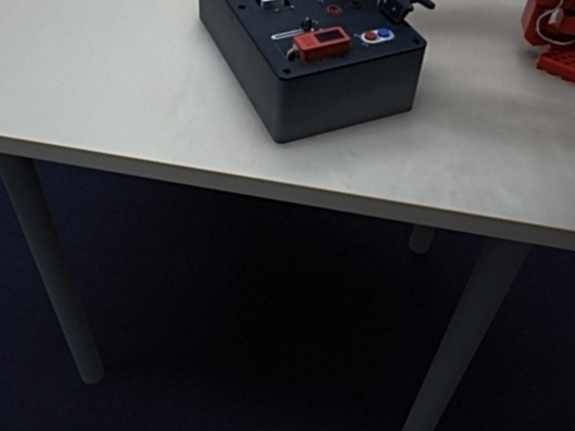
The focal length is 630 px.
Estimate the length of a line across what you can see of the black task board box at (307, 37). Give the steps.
True size: about 21.8 cm
Edges: (216, 44), (414, 29)
Size in pixels = sqrt((414 - 216)^2 + (44 - 29)^2) = 199 px
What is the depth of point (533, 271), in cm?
138.6
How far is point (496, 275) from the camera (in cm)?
71.0
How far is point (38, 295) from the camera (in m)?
1.37
